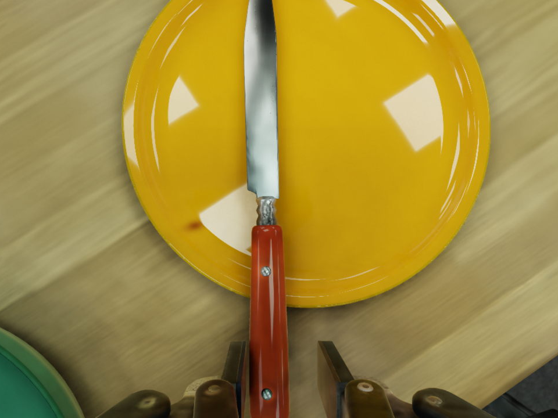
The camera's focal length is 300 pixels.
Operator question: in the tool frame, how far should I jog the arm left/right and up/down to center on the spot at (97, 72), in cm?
9 cm left and 14 cm up.
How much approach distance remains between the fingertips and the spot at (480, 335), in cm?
2 cm.
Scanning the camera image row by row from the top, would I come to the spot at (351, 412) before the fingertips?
No.
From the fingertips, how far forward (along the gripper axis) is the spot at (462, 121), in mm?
14 mm.
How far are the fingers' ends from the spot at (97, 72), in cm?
17 cm.
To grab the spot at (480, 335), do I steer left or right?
Right.
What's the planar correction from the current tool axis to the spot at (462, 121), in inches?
4 in right and 5 in up.
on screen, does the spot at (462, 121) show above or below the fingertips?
Above.
